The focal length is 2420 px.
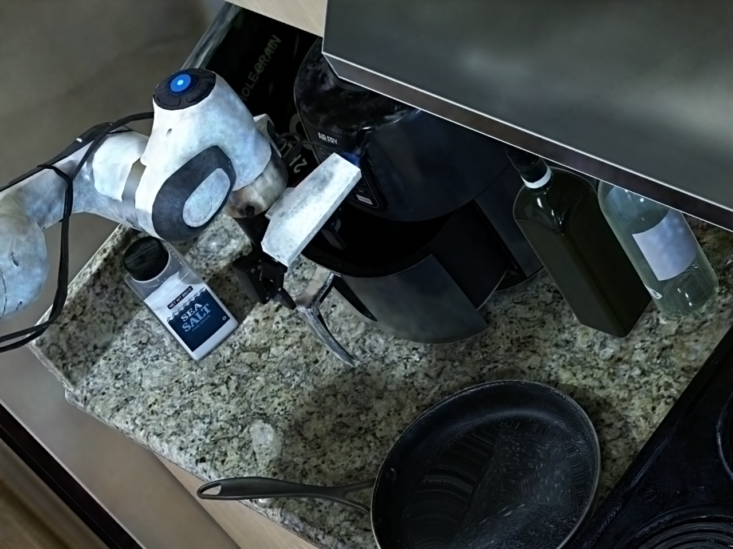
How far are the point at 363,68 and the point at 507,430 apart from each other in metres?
0.902

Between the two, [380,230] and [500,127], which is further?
[380,230]

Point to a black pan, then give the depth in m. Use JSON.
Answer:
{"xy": [483, 464], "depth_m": 2.737}

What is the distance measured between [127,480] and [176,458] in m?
0.296

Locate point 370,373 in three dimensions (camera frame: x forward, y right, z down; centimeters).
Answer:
(289.5, 0.5, 11.9)

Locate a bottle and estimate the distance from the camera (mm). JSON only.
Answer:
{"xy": [184, 316], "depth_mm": 2974}

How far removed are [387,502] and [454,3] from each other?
973 millimetres

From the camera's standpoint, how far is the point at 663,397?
2.689 m

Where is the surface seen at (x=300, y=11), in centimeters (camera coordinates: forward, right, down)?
(235.8, -6.4, -25.7)

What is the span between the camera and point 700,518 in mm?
2511

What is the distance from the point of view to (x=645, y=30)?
1.767 metres

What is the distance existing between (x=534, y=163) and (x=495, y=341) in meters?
0.330

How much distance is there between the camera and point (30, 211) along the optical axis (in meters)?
2.524

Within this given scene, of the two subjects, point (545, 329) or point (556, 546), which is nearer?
point (556, 546)

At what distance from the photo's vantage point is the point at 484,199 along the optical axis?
275.7 centimetres

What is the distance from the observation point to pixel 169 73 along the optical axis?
3.059m

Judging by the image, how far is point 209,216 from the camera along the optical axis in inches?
100.65

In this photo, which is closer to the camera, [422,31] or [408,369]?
[422,31]

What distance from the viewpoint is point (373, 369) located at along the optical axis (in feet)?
9.504
